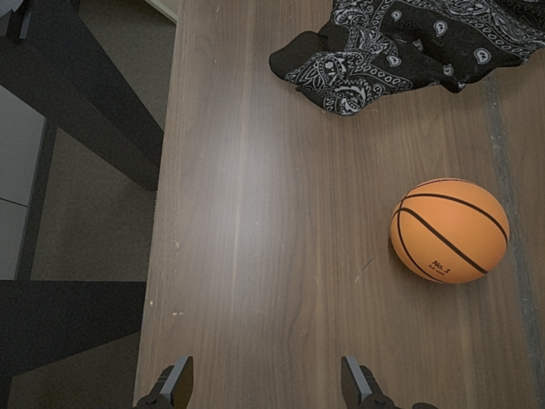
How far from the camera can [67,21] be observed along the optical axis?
1.981 feet

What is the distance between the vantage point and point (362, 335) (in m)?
0.401

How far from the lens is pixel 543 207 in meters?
0.437

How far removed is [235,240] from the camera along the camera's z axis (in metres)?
0.429

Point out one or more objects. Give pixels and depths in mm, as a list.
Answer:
- orange ball (425, 234): 330 mm

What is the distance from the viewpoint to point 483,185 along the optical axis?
17.49 inches

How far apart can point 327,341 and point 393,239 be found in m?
0.147

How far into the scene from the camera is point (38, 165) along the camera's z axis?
1304 millimetres

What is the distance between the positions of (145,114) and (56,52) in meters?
0.398

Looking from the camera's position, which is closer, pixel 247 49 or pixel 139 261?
pixel 247 49

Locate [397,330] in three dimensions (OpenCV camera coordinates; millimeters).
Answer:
(153, 154, 402)

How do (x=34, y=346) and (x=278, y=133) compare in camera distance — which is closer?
(x=278, y=133)

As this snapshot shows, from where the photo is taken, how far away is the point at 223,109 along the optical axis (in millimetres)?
472

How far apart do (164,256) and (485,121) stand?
1.572ft

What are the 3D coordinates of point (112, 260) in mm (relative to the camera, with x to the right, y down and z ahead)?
(-623, 217, 1284)

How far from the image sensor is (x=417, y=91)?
1.566 ft

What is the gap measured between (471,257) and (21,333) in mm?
622
